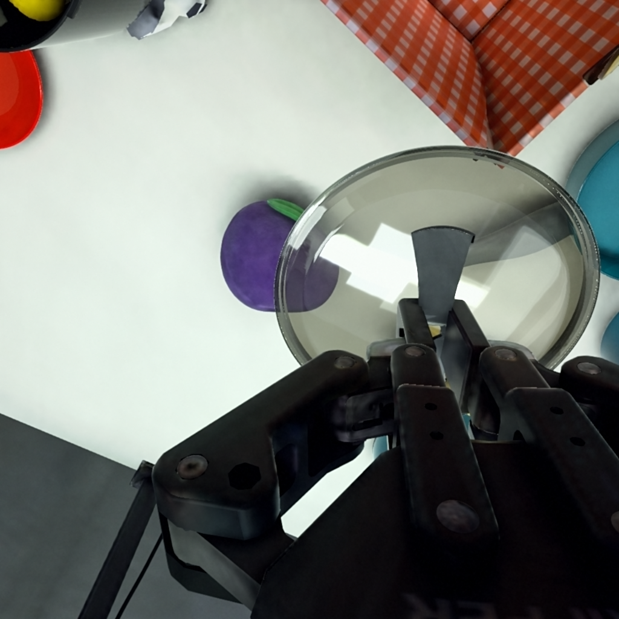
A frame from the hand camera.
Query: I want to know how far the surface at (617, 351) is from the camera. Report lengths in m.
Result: 0.350 m
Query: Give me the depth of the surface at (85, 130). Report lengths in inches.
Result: 13.1 in
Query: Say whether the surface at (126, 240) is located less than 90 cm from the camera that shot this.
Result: Yes
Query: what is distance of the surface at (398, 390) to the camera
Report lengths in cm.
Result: 10.3 cm
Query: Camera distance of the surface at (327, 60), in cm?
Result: 29.2 cm
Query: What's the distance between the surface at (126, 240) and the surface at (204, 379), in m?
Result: 0.149 m
